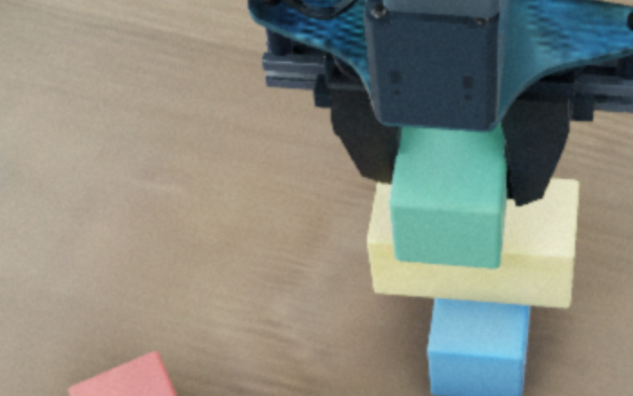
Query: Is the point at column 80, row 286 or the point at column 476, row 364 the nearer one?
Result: the point at column 476, row 364
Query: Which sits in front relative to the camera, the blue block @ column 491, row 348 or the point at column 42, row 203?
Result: the blue block @ column 491, row 348
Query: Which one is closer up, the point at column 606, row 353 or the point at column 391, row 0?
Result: the point at column 391, row 0
